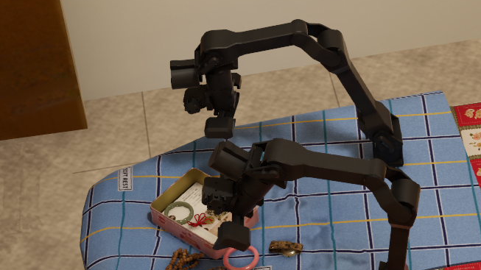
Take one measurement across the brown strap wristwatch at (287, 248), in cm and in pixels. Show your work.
Physical size ≈ 7.2 cm
Edges: (269, 245), (301, 251)
Size in the image = √((301 - 269)² + (251 - 245)²) = 33 px
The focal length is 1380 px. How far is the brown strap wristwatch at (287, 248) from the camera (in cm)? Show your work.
Depth = focal length × physical size / size in the image = 1380 × 7.2 / 33 = 301.1 cm
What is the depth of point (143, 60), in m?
4.319
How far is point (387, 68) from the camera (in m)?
4.408
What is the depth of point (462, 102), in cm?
426.8
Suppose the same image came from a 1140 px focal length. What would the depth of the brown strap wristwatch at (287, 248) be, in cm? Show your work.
Depth = focal length × physical size / size in the image = 1140 × 7.2 / 33 = 248.7 cm
